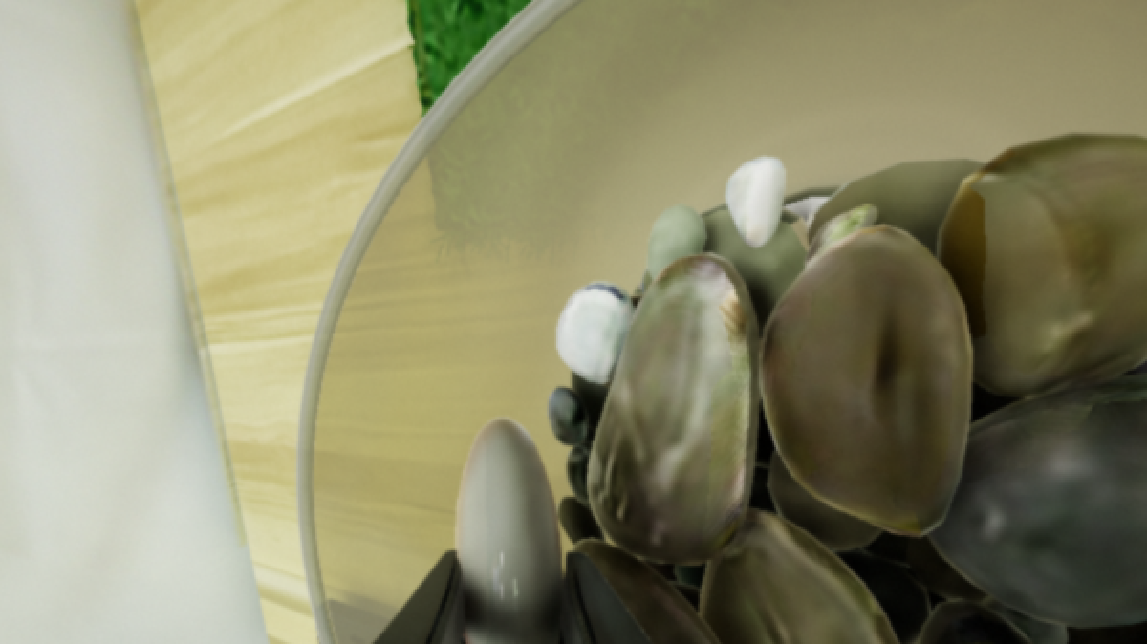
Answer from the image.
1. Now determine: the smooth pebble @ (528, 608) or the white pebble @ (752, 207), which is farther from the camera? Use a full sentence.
Seen from the camera, of the smooth pebble @ (528, 608) and the white pebble @ (752, 207) the further one is the white pebble.
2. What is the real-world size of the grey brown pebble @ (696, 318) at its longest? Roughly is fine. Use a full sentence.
The longest visible dimension of the grey brown pebble @ (696, 318) is 3 inches.
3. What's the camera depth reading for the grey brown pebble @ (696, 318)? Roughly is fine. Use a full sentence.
The z-distance from the camera to the grey brown pebble @ (696, 318) is 4 inches.
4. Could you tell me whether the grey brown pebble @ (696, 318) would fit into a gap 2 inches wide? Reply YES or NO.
YES
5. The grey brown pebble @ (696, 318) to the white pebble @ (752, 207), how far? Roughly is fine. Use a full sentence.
Between the grey brown pebble @ (696, 318) and the white pebble @ (752, 207), the distance is 1 inch.
